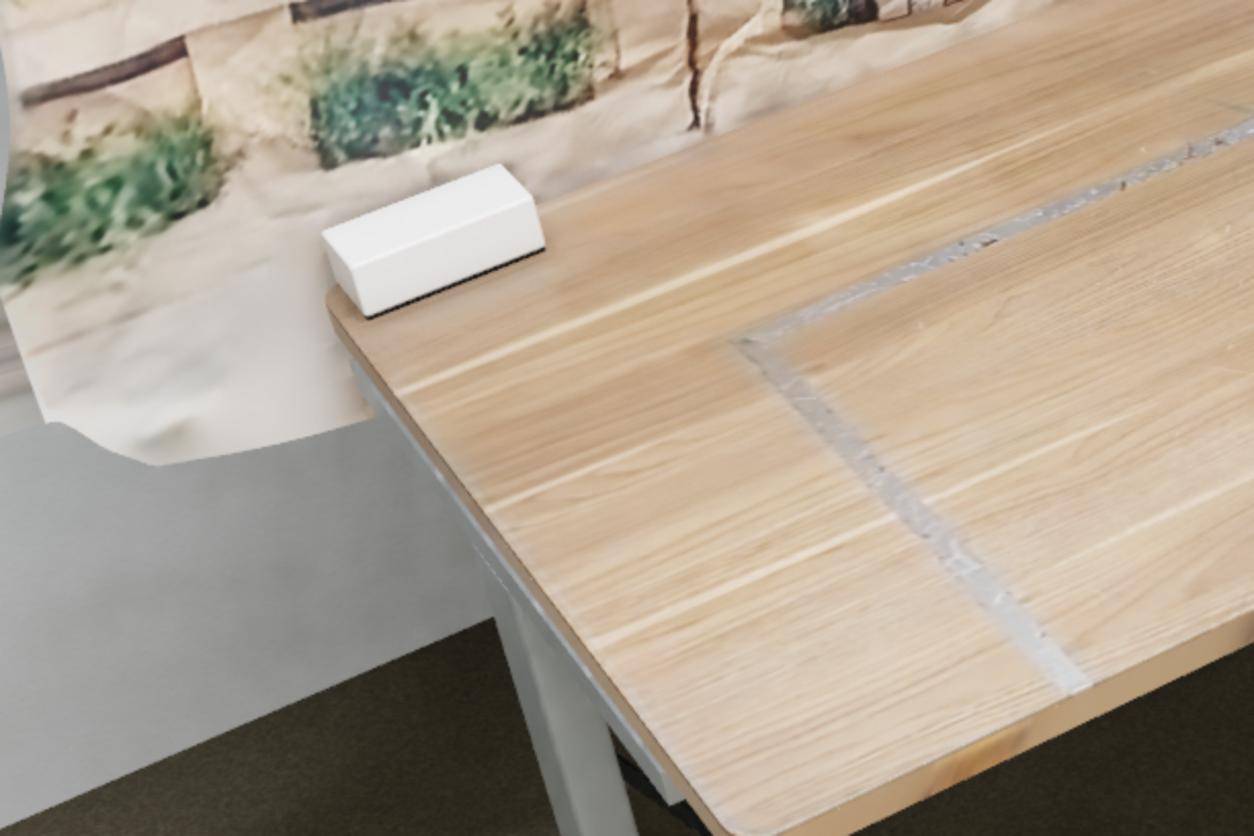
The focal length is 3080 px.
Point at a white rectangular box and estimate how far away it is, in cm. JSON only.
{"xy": [503, 222], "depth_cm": 216.0}
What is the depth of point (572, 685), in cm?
201.9
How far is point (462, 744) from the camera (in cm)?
312.3
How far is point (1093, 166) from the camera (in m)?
2.182
